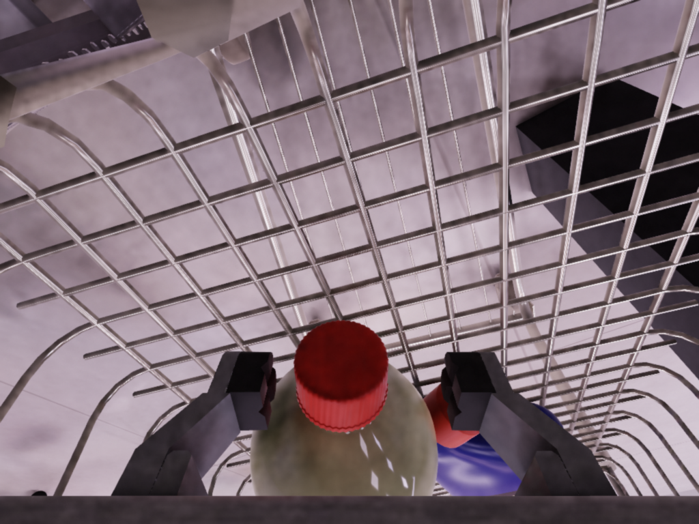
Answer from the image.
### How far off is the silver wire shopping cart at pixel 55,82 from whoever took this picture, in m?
0.035 m

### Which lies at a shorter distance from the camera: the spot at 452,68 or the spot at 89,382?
the spot at 452,68

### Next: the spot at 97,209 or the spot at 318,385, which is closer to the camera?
the spot at 318,385

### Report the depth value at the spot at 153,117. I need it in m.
0.095 m

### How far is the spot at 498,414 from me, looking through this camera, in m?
0.098 m

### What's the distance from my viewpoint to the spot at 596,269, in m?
0.802 m

